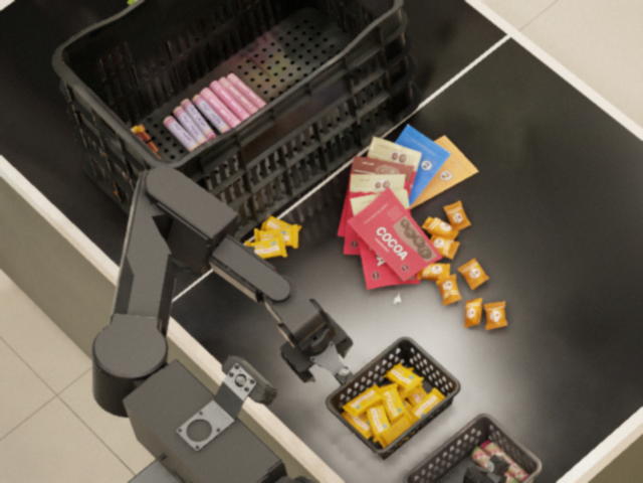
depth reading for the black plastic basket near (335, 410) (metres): 4.3
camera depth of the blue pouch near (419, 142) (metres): 4.6
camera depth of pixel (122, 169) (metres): 4.5
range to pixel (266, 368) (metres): 4.5
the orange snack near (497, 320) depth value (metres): 4.4
